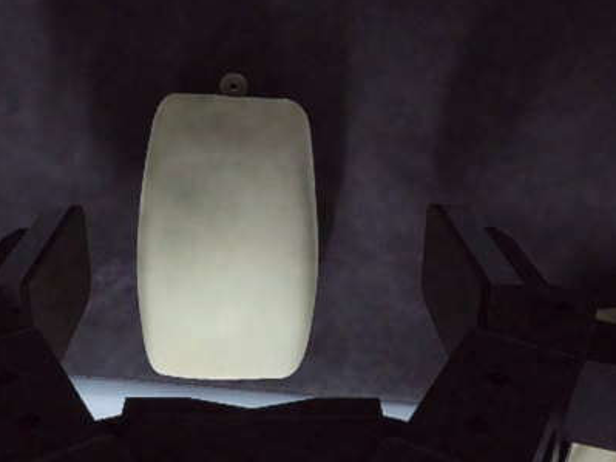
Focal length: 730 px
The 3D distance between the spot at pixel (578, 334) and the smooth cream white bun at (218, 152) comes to 7.1 centimetres.
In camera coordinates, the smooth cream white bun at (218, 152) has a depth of 14.0 centimetres.
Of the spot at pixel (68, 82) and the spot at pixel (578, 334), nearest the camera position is the spot at pixel (578, 334).
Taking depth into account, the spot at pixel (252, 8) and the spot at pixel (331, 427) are 10.7 centimetres apart.
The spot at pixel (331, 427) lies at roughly 8.5 centimetres from the camera.
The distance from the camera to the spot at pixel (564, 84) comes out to 17.4 centimetres.
